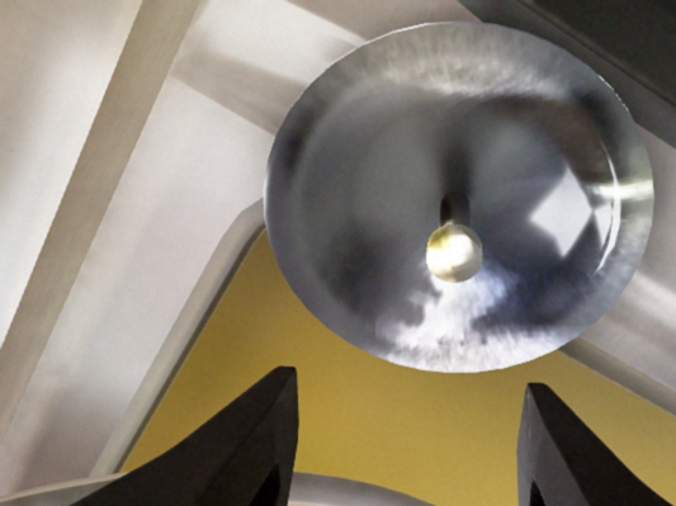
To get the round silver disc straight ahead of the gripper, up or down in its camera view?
Up.

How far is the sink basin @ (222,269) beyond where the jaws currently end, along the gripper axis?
About 0.054 m.

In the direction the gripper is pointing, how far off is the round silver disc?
About 0.047 m.

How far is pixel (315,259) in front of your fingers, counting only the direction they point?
About 0.042 m.

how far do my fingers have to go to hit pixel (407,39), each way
Left 0.002 m, up 0.047 m and forward 0.041 m.

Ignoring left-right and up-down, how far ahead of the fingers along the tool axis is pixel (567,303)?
About 0.041 m.

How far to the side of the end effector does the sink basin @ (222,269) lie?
Left 0.045 m.

